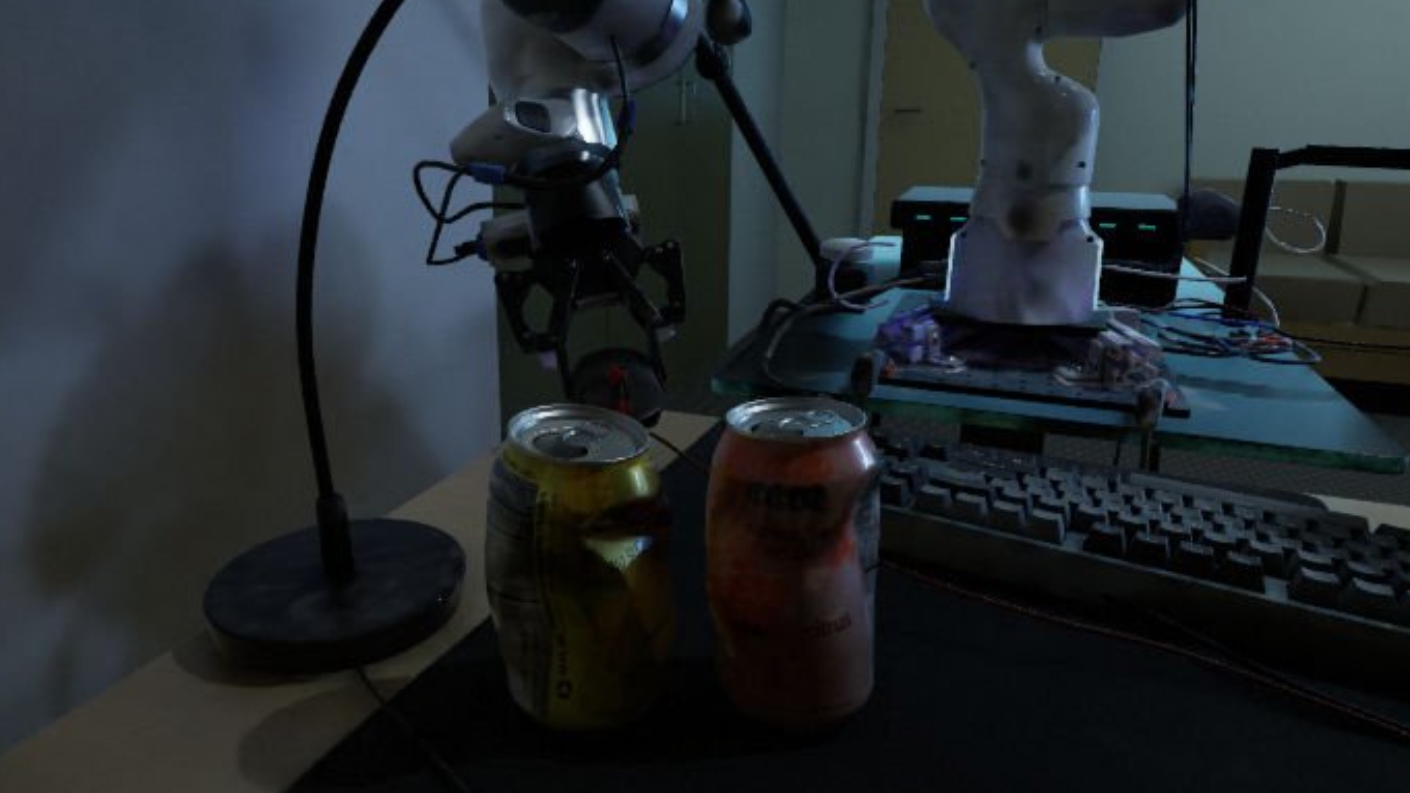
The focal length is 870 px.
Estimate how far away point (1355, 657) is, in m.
0.374
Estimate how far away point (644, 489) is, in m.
0.317
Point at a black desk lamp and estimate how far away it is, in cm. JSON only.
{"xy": [292, 620], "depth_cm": 38.6}
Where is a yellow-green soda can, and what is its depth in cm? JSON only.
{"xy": [586, 667], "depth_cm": 32.5}
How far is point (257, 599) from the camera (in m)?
0.403
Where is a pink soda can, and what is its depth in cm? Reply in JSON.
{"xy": [783, 454], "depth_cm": 31.5}
